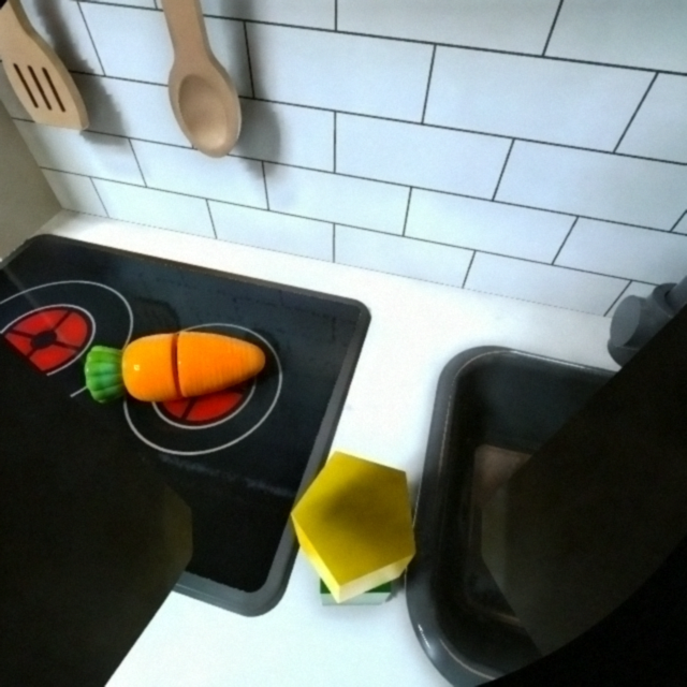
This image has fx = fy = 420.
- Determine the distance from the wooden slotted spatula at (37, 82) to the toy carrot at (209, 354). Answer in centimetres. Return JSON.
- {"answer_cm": 19.7}
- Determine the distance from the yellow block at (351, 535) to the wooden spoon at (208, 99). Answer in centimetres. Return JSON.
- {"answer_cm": 22.3}
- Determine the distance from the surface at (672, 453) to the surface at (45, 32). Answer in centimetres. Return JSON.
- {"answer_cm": 35.0}
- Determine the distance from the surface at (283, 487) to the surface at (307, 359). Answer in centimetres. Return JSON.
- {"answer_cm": 8.0}
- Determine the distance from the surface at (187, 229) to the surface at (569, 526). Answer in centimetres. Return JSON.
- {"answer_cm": 33.8}
